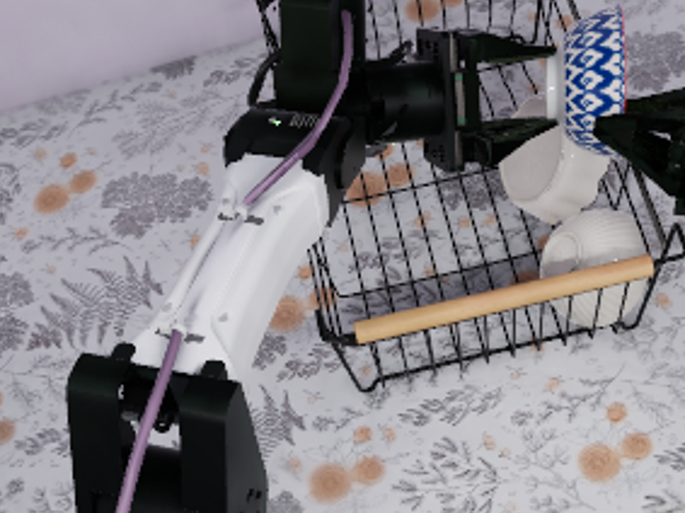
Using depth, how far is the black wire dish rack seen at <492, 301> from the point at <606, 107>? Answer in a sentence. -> I'd say 0.177m.
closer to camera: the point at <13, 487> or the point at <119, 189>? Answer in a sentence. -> Pretty sure it's the point at <13, 487>.
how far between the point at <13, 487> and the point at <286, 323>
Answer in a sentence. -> It's about 0.321m.
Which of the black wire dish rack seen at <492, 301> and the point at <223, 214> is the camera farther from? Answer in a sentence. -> That would be the black wire dish rack seen at <492, 301>.
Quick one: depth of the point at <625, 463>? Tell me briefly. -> Somewhere near 0.906m.
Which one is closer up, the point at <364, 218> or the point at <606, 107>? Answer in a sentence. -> That would be the point at <606, 107>.
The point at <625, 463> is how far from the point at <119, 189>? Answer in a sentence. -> I get 0.644m.
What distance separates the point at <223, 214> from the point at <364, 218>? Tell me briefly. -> Looks like 0.501m.
